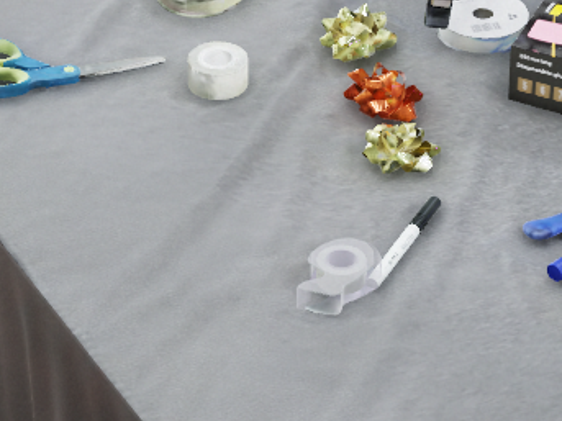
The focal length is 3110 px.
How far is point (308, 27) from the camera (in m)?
2.850
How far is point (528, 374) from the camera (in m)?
2.432
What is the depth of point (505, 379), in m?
2.428
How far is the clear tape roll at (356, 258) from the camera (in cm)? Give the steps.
Actual span ≈ 5.9 cm
Edges: (311, 276), (381, 276)
Span in pixels = 381 - 311 = 70 px
Distance = focal length · actual span / span in pixels = 3110 · 5.9 / 70 = 262.1 cm
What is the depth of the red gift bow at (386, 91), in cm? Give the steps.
Actual span ≈ 6.2 cm
Edges: (350, 85), (420, 98)
Span in pixels = √((420 - 350)² + (98 - 85)²) = 71 px
Distance = focal length · actual span / span in pixels = 3110 · 6.2 / 71 = 271.6 cm
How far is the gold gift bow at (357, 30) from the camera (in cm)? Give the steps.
Actual span ≈ 6.2 cm
Edges: (324, 45), (386, 19)
Span in pixels = √((386 - 324)² + (45 - 19)²) = 67 px
Distance = focal length · actual span / span in pixels = 3110 · 6.2 / 67 = 287.8 cm
